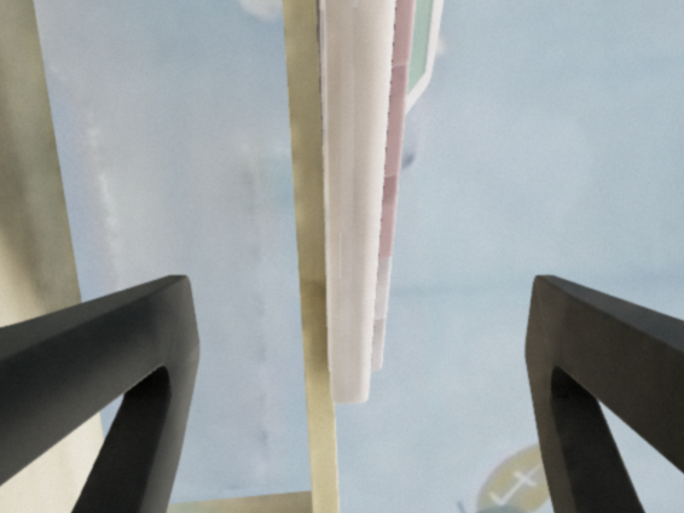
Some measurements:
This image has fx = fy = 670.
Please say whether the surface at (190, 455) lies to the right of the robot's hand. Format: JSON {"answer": false}
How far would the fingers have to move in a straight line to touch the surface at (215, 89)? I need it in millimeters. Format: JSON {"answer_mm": 195}
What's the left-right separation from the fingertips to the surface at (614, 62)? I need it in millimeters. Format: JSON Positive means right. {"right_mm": 102}
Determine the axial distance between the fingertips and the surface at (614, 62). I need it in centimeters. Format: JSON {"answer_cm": 20.2}
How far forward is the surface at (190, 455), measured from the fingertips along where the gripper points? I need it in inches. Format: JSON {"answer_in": 6.0}
